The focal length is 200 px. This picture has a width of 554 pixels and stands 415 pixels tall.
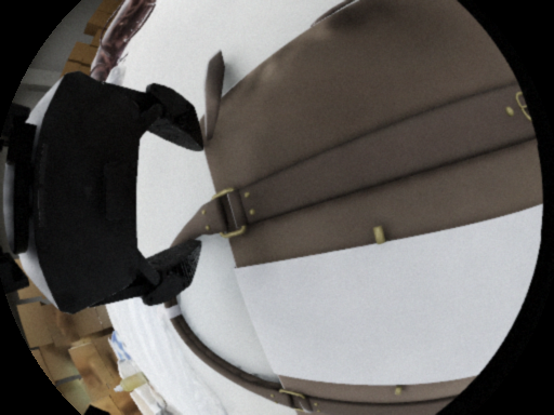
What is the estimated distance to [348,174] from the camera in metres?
0.10

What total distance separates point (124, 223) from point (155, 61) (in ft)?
1.51

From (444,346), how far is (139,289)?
18.6 centimetres

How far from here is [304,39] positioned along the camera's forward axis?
10.5 cm

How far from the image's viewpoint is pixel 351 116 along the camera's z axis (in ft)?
0.32

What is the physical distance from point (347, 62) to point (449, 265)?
129mm

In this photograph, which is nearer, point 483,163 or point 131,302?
point 483,163

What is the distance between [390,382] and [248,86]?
0.26 metres

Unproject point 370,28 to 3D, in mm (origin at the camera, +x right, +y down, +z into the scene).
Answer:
(60, -115, 78)

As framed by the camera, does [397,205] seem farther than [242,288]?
No

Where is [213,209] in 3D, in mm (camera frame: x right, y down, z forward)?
(-53, 1, 158)

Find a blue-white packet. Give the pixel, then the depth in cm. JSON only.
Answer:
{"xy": [118, 344], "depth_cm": 65.5}

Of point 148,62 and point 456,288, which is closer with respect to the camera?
point 456,288

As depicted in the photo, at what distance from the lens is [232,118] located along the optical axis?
0.15 m

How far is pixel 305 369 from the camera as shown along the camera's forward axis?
0.412 ft

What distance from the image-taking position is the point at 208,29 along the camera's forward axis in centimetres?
20.6

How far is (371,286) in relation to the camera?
0.326ft

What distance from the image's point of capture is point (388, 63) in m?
0.08
